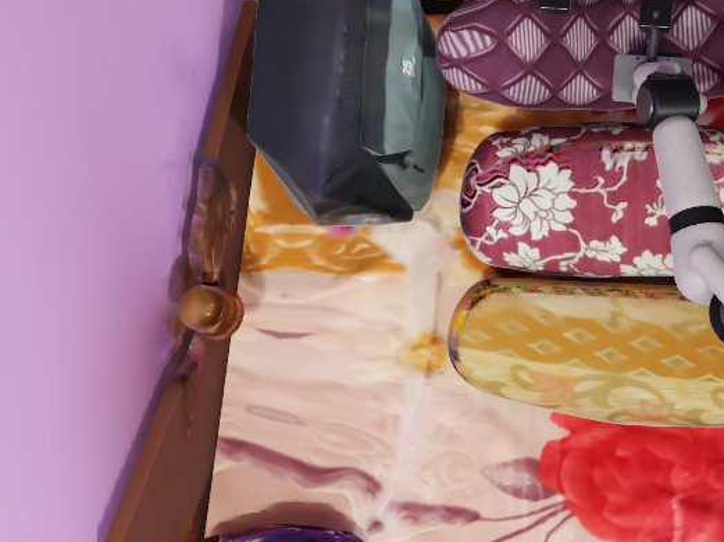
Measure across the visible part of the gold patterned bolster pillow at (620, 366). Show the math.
Physical size ≈ 20.8 cm
Endpoints: (618, 423), (625, 283)
Apparent size = √((625 - 618)² + (423 - 283)²) = 140 px
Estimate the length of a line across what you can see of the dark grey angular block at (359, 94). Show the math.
Physical size ≈ 32.1 cm
Endpoints: (250, 94), (445, 94)
Apparent size = 445 - 250 = 195 px
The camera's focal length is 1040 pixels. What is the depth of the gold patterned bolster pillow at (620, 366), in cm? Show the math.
Depth = focal length · physical size / apparent size = 1040 · 20.8 / 140 = 154.5 cm
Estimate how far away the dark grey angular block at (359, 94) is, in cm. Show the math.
Depth = focal length · physical size / apparent size = 1040 · 32.1 / 195 = 171.2 cm
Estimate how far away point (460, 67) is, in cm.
154.7
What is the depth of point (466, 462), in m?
1.62
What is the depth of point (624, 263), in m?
1.58
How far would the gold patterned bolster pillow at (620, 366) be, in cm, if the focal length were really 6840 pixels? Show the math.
Depth = focal length · physical size / apparent size = 6840 · 20.8 / 140 = 1016.2 cm
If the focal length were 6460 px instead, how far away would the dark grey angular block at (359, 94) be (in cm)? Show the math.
Depth = focal length · physical size / apparent size = 6460 · 32.1 / 195 = 1063.4 cm
